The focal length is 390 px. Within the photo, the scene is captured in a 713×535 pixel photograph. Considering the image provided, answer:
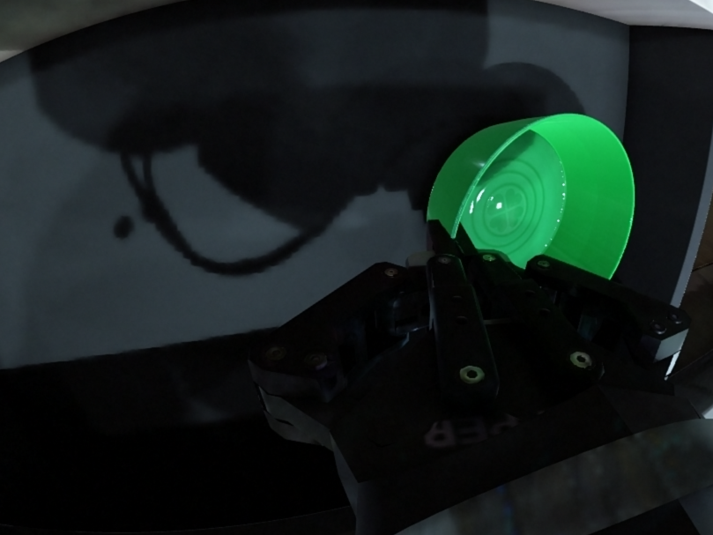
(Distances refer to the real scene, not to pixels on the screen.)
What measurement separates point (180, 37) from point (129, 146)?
0.175ft

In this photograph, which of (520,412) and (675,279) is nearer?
(520,412)

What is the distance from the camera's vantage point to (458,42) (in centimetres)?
16.3

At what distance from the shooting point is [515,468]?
1.64 inches

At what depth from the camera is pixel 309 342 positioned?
0.094 m

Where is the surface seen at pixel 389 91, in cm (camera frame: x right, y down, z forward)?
(1.5, -8.2, 16.8)

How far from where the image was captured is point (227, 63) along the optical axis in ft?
0.482

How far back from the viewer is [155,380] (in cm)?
20.9

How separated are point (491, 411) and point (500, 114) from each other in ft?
0.537

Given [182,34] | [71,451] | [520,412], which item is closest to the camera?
[520,412]

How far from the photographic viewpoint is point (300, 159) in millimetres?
174

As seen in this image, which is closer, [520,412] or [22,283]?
[520,412]

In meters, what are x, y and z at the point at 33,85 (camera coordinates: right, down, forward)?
(-0.152, -0.083, 0.124)

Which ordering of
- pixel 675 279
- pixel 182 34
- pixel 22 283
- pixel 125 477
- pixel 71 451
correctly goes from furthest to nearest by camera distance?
pixel 125 477 > pixel 71 451 > pixel 675 279 > pixel 22 283 > pixel 182 34

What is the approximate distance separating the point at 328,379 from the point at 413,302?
0.047m

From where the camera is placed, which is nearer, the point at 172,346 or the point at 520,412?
the point at 520,412

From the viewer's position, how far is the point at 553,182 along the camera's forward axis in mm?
204

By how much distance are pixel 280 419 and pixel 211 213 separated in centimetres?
11.4

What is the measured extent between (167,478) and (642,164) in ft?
1.334

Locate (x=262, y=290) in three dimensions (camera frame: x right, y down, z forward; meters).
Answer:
(-0.049, 0.012, 0.200)

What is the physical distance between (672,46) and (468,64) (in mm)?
130

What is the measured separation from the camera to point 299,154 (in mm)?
173

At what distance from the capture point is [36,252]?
15.8 cm
